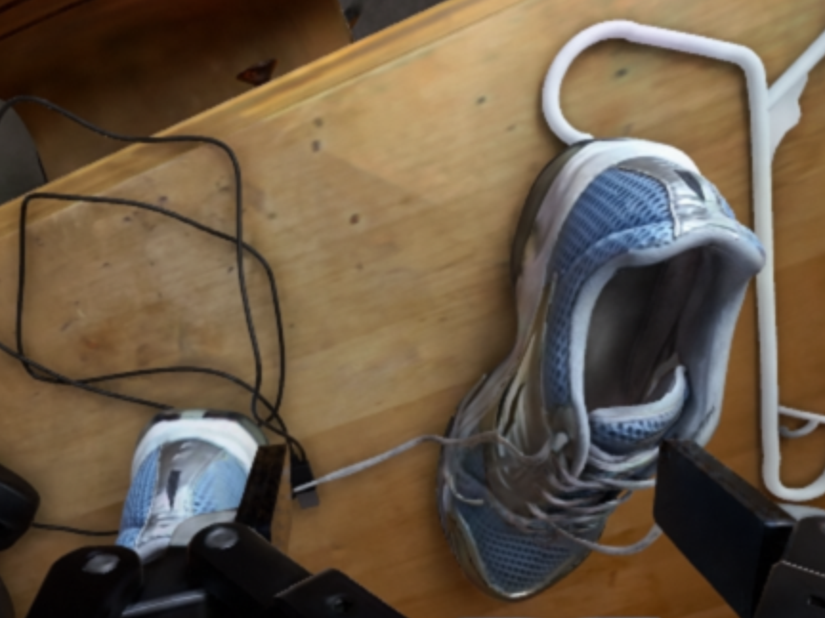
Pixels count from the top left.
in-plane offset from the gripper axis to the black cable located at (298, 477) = 0.06 m left, 0.11 m down
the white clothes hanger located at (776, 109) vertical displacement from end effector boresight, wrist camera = 0.10 m up
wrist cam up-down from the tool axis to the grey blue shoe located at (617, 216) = 0.05 m up
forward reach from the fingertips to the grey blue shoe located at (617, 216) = 0.11 m
